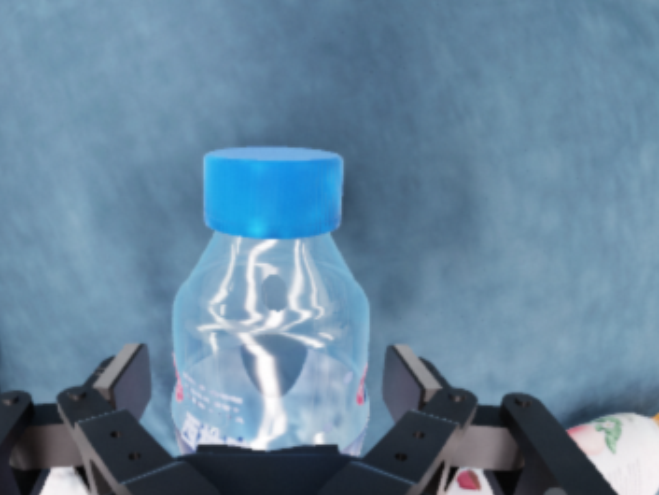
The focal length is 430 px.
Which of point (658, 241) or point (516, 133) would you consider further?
point (658, 241)

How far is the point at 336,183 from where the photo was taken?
0.116 metres

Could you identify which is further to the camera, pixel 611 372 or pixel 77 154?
pixel 611 372

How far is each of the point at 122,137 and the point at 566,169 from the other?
17.8 cm

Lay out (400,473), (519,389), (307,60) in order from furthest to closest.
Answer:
1. (519,389)
2. (307,60)
3. (400,473)

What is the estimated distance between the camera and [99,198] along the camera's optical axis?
0.149 m

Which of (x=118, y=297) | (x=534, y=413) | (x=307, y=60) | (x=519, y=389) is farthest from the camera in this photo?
(x=519, y=389)

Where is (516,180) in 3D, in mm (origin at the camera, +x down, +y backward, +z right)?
(-28, -161, 76)

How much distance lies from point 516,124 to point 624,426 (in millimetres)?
175

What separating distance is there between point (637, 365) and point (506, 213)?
14.7cm

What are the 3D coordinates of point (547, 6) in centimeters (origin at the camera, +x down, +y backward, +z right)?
(-9.5, -13.7, 8.9)

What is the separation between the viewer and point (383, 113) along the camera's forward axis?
0.148 meters

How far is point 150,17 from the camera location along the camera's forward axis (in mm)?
128

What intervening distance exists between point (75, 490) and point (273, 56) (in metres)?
0.238

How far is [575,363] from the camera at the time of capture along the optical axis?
7.83 inches

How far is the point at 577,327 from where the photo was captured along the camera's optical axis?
190 mm

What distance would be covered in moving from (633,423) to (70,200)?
305 millimetres

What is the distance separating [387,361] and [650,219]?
0.154 meters

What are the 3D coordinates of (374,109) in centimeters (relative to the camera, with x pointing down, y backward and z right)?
(-4.9, -14.8, 1.7)

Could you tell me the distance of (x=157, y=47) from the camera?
0.434ft

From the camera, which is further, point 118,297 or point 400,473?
point 118,297

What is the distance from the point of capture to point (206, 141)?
14.6 centimetres

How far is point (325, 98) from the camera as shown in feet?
0.475
